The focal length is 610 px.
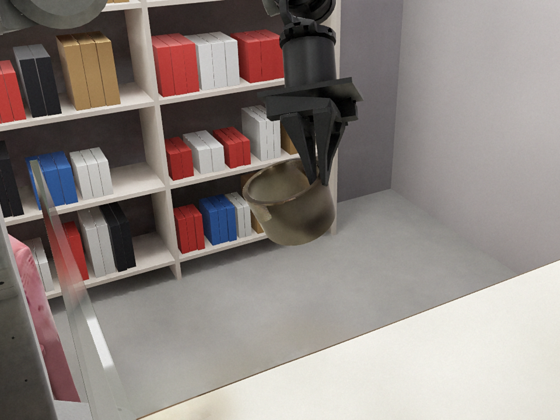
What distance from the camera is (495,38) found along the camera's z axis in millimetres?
2280

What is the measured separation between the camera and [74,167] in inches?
86.84

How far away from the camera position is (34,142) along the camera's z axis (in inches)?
89.83

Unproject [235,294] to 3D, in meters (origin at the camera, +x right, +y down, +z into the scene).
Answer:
(-0.173, 0.334, 2.409)

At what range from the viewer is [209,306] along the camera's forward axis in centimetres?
234.9

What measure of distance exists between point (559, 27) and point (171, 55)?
1.32 meters

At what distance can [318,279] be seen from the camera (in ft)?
8.15

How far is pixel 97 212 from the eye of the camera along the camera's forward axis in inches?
93.46

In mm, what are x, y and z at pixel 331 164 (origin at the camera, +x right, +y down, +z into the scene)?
(55, -49, 656)

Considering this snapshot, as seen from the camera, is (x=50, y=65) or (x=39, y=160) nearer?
(x=50, y=65)

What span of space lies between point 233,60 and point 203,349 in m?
1.04

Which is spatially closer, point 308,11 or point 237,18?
point 308,11

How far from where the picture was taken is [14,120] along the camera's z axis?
2.00m

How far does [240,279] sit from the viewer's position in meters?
2.50

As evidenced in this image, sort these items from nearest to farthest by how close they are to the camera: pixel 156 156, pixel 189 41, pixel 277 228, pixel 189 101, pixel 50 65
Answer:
1. pixel 277 228
2. pixel 50 65
3. pixel 189 41
4. pixel 156 156
5. pixel 189 101

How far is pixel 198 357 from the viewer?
2.10 meters

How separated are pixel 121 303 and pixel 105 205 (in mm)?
391

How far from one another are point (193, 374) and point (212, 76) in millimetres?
1047

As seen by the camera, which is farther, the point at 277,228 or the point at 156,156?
the point at 156,156

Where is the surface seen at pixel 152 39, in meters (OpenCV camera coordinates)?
(-0.454, -0.609, 2.201)

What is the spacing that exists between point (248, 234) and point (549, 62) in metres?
1.34

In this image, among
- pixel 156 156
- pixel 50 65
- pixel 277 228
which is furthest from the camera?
pixel 156 156

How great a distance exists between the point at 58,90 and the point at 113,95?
0.914 ft
